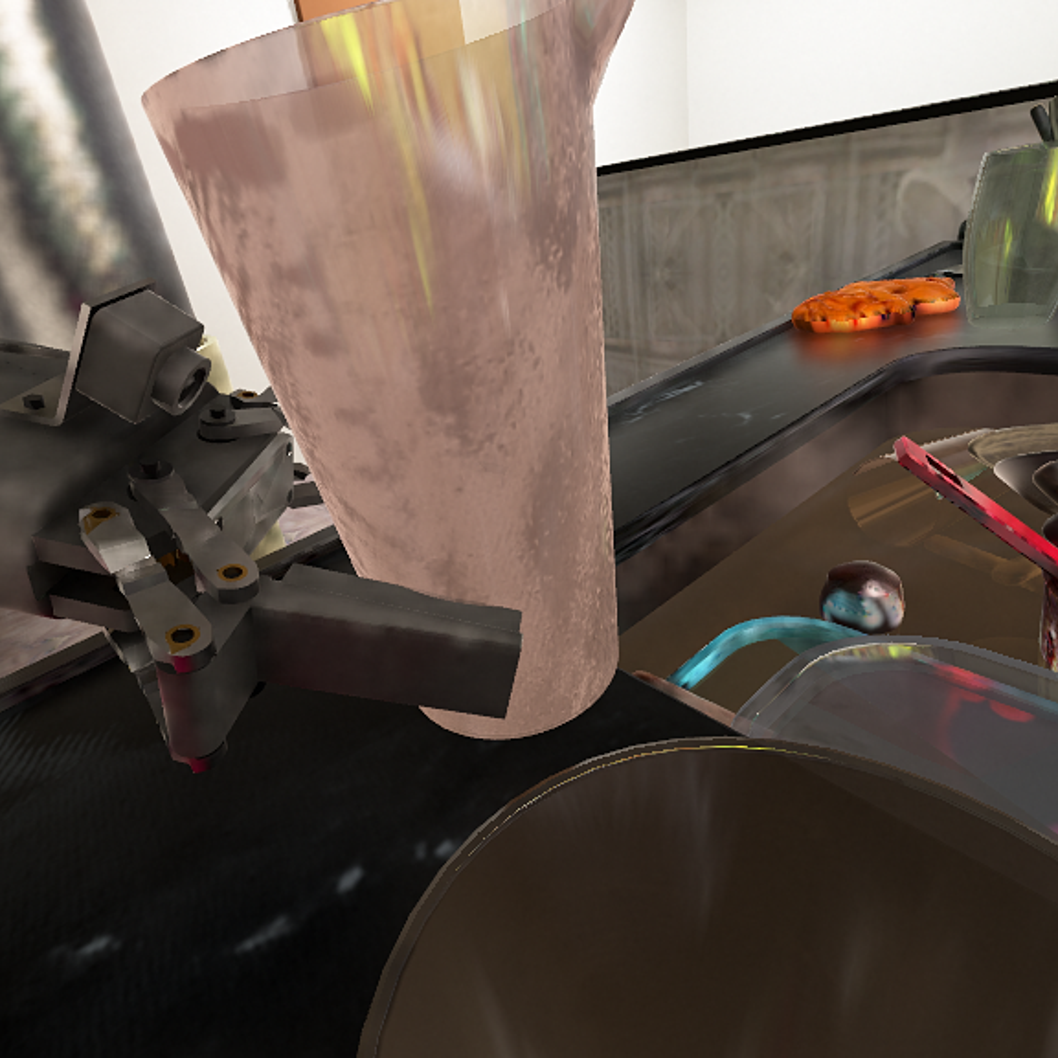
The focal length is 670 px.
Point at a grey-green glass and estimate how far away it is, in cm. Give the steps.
Location: (1009, 241)
Edge pixels: (1013, 328), (1044, 141)
Apparent span = √((1044 − 1013)² + (328 − 141)²) = 190 px
Real span ≈ 13.6 cm
Depth = focal length × real span ÷ apparent span = 670 × 13.6 ÷ 190 = 48.0 cm
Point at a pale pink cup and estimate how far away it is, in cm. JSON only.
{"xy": [408, 393], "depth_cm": 12.0}
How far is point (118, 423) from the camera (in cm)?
17.8
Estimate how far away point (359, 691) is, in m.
0.15
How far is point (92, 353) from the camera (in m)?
0.16
